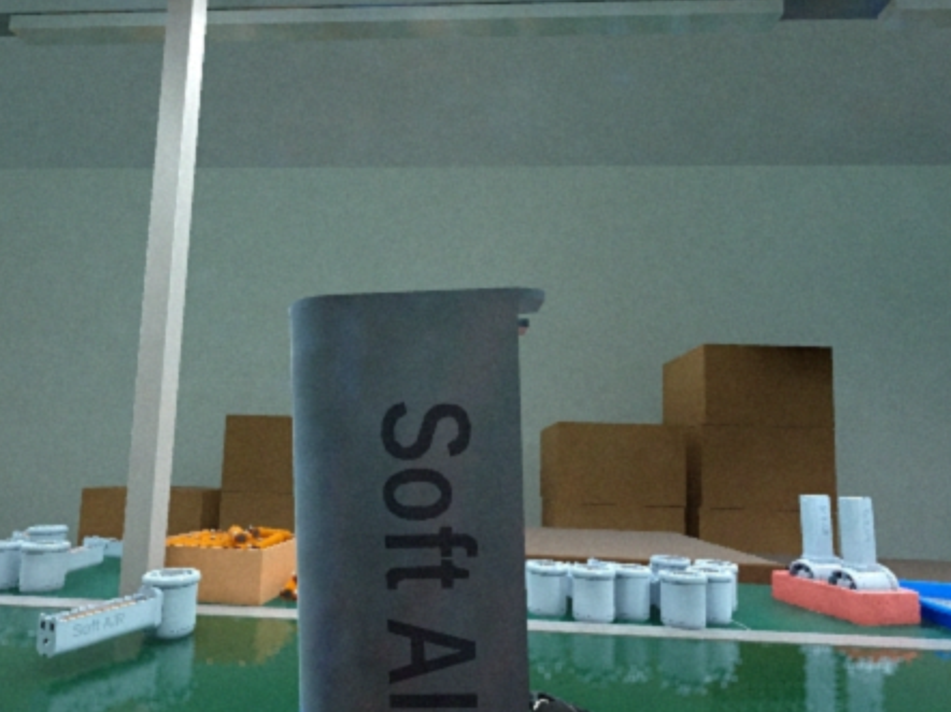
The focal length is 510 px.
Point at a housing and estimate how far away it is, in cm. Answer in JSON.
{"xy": [381, 465], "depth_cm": 6.3}
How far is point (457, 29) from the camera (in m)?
0.806
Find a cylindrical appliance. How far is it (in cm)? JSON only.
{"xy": [588, 607], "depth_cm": 63.2}
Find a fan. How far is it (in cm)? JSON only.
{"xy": [104, 622], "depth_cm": 47.5}
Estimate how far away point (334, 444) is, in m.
0.063
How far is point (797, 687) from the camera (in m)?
0.460
